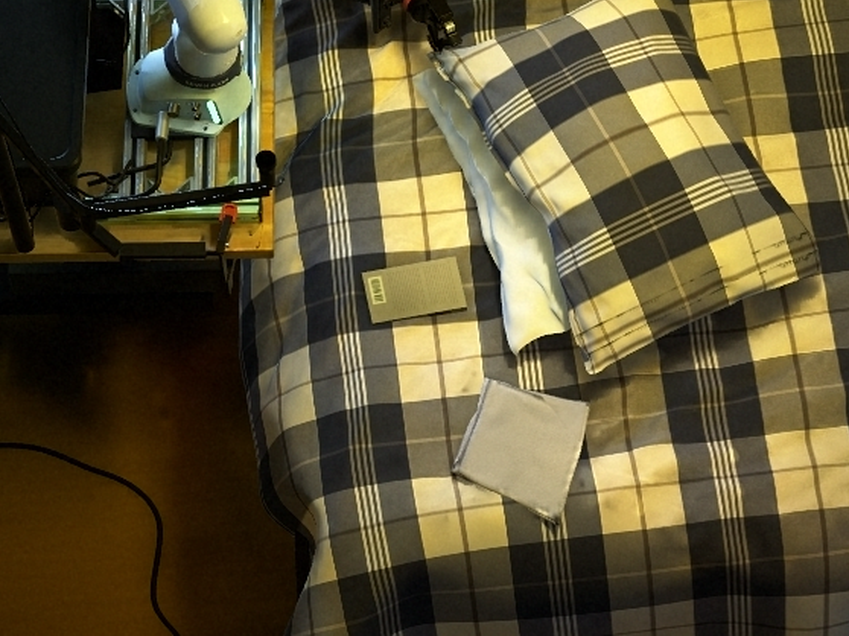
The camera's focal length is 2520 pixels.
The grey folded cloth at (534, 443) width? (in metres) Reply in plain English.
roughly 0.20 meters
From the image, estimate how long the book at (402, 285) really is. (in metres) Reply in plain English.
That's around 0.17 meters.
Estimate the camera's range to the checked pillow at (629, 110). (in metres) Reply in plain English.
Depth: 4.40 meters.
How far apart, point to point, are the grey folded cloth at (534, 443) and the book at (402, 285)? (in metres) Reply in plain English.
approx 0.39 meters
